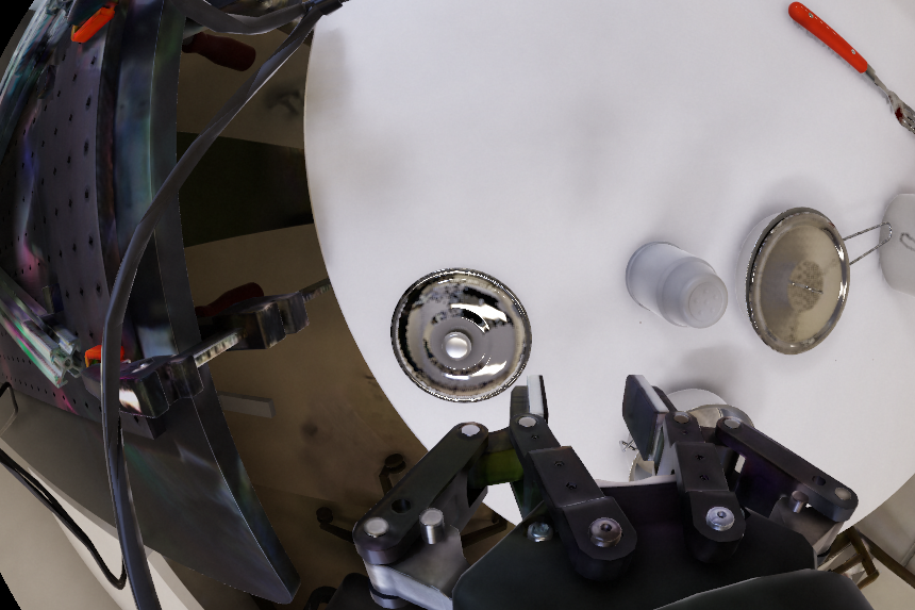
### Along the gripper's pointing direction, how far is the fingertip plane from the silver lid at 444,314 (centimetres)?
Close to 7.8 centimetres.

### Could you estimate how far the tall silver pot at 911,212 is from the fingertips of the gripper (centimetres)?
Approximately 31.2 centimetres.

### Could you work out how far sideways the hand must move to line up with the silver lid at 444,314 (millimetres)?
74 millimetres left, roughly.

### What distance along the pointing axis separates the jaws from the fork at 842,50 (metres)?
0.071 metres ahead.

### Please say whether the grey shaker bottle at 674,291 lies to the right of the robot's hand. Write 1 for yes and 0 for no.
1

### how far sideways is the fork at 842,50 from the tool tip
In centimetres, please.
22.8 centimetres right to line up with the fork at 842,50.

